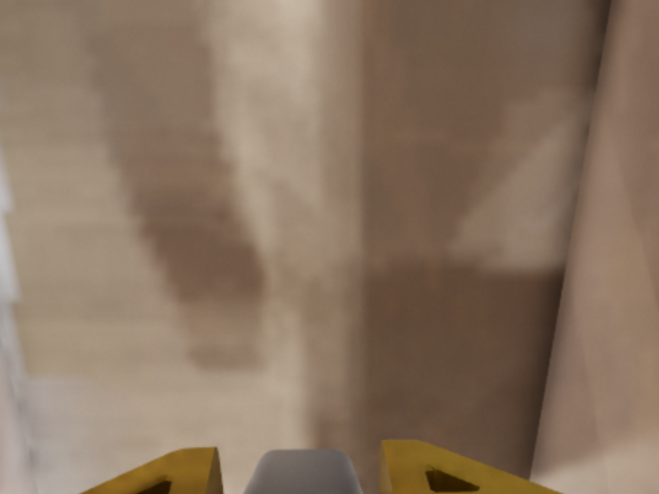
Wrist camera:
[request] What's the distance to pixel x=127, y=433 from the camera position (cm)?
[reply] 15.9 cm
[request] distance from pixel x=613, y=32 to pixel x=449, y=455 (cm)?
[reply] 6.9 cm
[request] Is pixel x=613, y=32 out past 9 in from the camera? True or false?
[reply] False
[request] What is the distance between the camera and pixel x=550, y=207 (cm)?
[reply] 13.8 cm
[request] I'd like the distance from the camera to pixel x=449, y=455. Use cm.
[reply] 8.7 cm
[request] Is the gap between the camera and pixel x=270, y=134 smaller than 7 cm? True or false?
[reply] False
